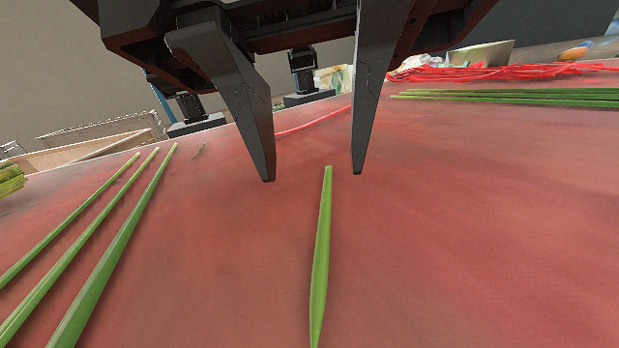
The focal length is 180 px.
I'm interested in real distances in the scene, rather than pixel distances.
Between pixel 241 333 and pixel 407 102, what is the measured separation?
0.323 metres

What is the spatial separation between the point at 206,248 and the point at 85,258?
0.075 meters

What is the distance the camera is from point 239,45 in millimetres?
98

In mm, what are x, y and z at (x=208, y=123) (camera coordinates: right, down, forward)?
(-266, -133, 476)

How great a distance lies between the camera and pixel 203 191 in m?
0.148

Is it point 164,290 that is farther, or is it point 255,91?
point 255,91

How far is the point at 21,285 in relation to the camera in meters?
0.094

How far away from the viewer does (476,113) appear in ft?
0.632

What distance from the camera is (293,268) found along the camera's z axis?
77 mm

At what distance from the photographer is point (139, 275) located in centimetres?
8.7

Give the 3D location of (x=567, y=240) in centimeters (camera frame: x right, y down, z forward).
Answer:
(9.7, 2.5, 6.8)

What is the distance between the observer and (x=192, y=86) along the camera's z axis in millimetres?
136

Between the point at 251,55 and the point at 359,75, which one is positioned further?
the point at 251,55

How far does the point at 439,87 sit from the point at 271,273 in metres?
0.409

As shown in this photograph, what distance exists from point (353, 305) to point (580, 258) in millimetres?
80

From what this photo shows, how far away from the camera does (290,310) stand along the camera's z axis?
0.064 m

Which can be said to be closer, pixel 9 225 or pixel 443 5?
pixel 443 5
